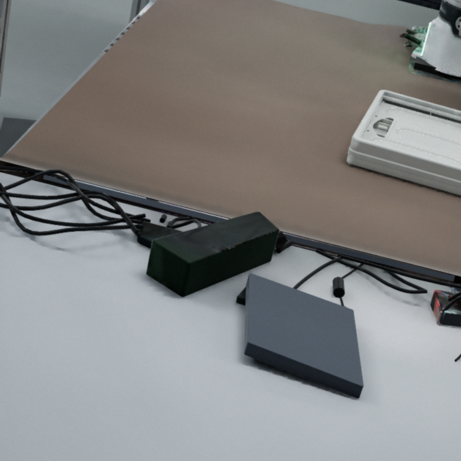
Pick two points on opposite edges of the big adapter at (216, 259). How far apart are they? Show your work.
Physical size: about 8.5 cm
Edge pixels: (207, 224), (222, 281)
Size in the image = sqrt((222 - 207)^2 + (281 - 224)^2) = 59 px
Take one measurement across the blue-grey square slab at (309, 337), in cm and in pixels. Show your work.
Physical size: about 15.7 cm
Edge pixels: (245, 314), (359, 355)
Size in the image = sqrt((359 - 245)^2 + (355 - 314)^2) = 121 px
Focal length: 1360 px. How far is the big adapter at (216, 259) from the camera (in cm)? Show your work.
Distance from the camera = focal length * physical size / size in the image = 1360 * 8.5 / 59 = 195.9 cm
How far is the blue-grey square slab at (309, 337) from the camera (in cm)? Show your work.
Distance from the camera = focal length * physical size / size in the image = 1360 * 15.7 / 121 = 176.5 cm
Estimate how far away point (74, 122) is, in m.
2.28
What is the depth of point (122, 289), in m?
1.82
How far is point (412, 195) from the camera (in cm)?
230.6
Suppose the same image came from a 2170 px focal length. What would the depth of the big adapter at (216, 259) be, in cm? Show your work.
Distance from the camera = focal length * physical size / size in the image = 2170 * 8.5 / 59 = 312.6 cm
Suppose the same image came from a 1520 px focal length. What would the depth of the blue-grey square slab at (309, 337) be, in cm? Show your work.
Distance from the camera = focal length * physical size / size in the image = 1520 * 15.7 / 121 = 197.2 cm
